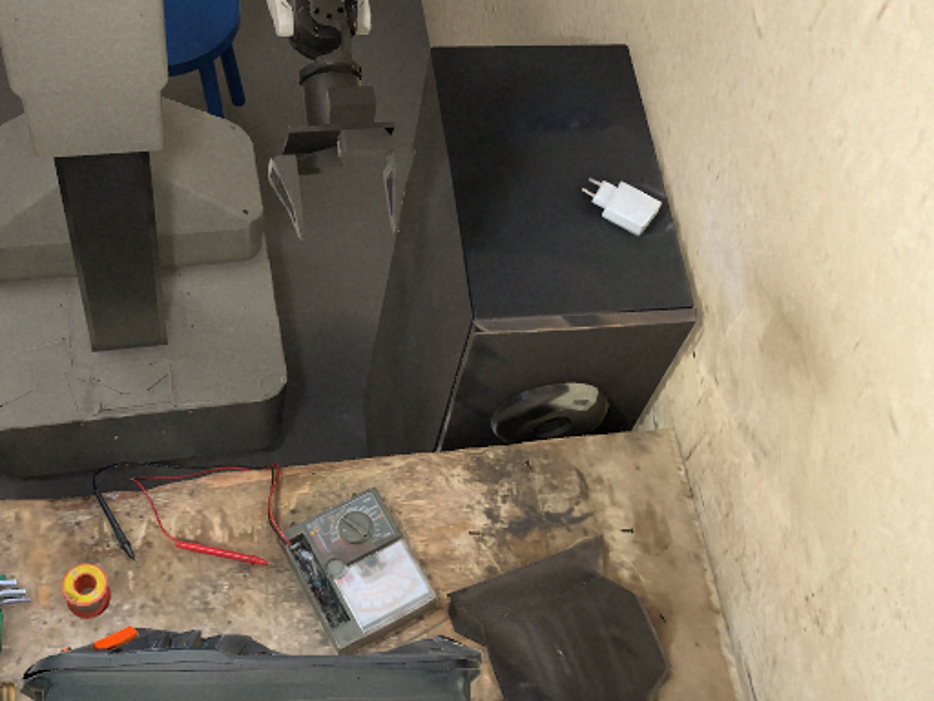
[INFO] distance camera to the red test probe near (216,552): 1.41 meters
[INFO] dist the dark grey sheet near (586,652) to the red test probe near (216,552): 0.43 meters
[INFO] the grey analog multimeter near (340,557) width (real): 0.13 meters
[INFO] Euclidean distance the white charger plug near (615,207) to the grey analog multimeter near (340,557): 0.51 meters
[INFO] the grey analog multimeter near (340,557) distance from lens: 1.40 meters
